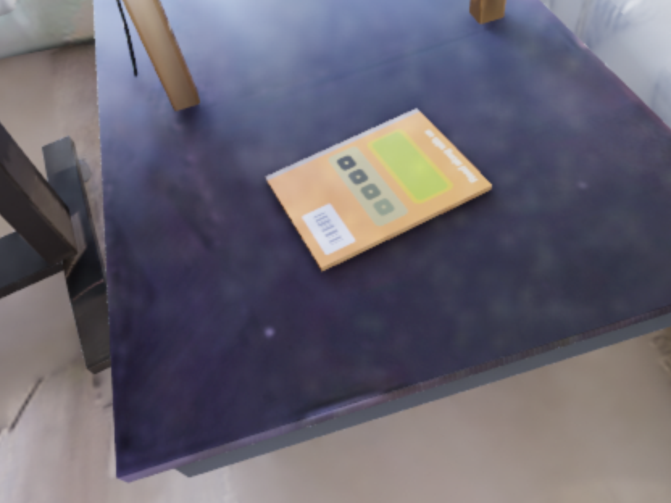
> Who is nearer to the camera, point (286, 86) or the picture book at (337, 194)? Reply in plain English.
The picture book at (337, 194) is closest.
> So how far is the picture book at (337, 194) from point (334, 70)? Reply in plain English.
~8.6 in
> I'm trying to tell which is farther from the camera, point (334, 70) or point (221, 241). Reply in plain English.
Point (334, 70), it's more distant.
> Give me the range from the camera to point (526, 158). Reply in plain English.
It's about 22.3 in away.
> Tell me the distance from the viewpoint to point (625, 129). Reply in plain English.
That's 22.6 in.
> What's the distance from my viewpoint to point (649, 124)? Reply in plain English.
Close to 22.6 in.
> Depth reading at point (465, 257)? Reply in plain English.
Depth: 19.9 in.
